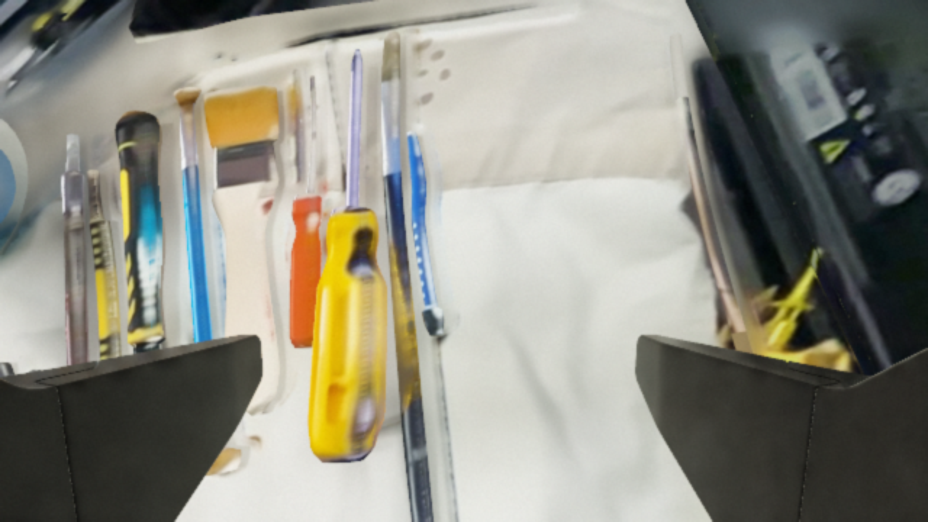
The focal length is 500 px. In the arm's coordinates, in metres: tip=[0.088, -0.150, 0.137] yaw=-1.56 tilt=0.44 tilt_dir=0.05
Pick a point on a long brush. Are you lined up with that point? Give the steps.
Long brush: pixel (408, 373)
Where the gripper would land: (459, 377)
Error right in the picture ~ -0.020 m
Error up in the picture ~ 0.001 m
Picture right, in the arm's axes = (cos(yaw), sin(yaw)) = (cos(-1.56), sin(-1.56)) = (0.011, -1.000)
Picture up, in the arm's axes = (-sin(yaw), cos(yaw)) = (1.000, 0.011)
Move = error right * picture right + error up * picture up = -0.020 * (0.011, -1.000) + 0.001 * (1.000, 0.011) = (0.001, 0.020) m
New position = tip + move = (0.088, -0.150) + (0.001, 0.020) = (0.089, -0.130) m
Distance to move = sqrt(0.001**2 + 0.020**2) = 0.02002 m
Lined up (within 0.02 m)? 0.02002 >= 0.02, so no
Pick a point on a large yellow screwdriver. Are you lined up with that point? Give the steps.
Large yellow screwdriver: pixel (355, 340)
Where the gripper would land: (459, 377)
Error right in the picture ~ -0.038 m
Error up in the picture ~ 0.012 m
Picture right, in the arm's axes = (cos(yaw), sin(yaw)) = (cos(-1.56), sin(-1.56)) = (0.011, -1.000)
Picture up, in the arm's axes = (-sin(yaw), cos(yaw)) = (1.000, 0.011)
Move = error right * picture right + error up * picture up = -0.038 * (0.011, -1.000) + 0.012 * (1.000, 0.011) = (0.012, 0.038) m
New position = tip + move = (0.088, -0.150) + (0.012, 0.038) = (0.100, -0.112) m
Distance to move = sqrt(0.012**2 + 0.038**2) = 0.040 m
Lined up (within 0.02 m)? 0.040 >= 0.02, so no
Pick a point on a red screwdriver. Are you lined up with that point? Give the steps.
Red screwdriver: pixel (308, 266)
Where the gripper would land: (459, 377)
Error right in the picture ~ -0.063 m
Error up in the picture ~ 0.044 m
Picture right, in the arm's axes = (cos(yaw), sin(yaw)) = (cos(-1.56), sin(-1.56)) = (0.011, -1.000)
Picture up, in the arm's axes = (-sin(yaw), cos(yaw)) = (1.000, 0.011)
Move = error right * picture right + error up * picture up = -0.063 * (0.011, -1.000) + 0.044 * (1.000, 0.011) = (0.043, 0.063) m
New position = tip + move = (0.088, -0.150) + (0.043, 0.063) = (0.131, -0.087) m
Distance to move = sqrt(0.043**2 + 0.063**2) = 0.076 m
Lined up (within 0.02 m)? 0.076 >= 0.02, so no
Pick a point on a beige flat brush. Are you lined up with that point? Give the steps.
Beige flat brush: pixel (250, 186)
Where the gripper would land: (459, 377)
Error right in the picture ~ -0.093 m
Error up in the picture ~ 0.082 m
Picture right, in the arm's axes = (cos(yaw), sin(yaw)) = (cos(-1.56), sin(-1.56)) = (0.011, -1.000)
Picture up, in the arm's axes = (-sin(yaw), cos(yaw)) = (1.000, 0.011)
Move = error right * picture right + error up * picture up = -0.093 * (0.011, -1.000) + 0.082 * (1.000, 0.011) = (0.081, 0.094) m
New position = tip + move = (0.088, -0.150) + (0.081, 0.094) = (0.169, -0.056) m
Distance to move = sqrt(0.081**2 + 0.094**2) = 0.124 m
Lined up (within 0.02 m)? 0.124 >= 0.02, so no
